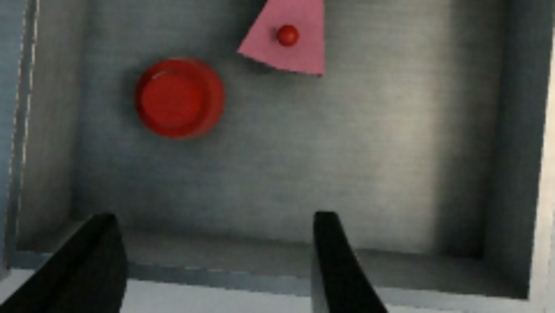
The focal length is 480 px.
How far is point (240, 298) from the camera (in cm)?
20.5
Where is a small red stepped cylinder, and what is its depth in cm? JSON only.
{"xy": [187, 84], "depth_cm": 17.2}
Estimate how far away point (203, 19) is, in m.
0.197
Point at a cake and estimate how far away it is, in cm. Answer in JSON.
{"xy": [291, 5], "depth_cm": 17.1}
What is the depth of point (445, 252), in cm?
19.6
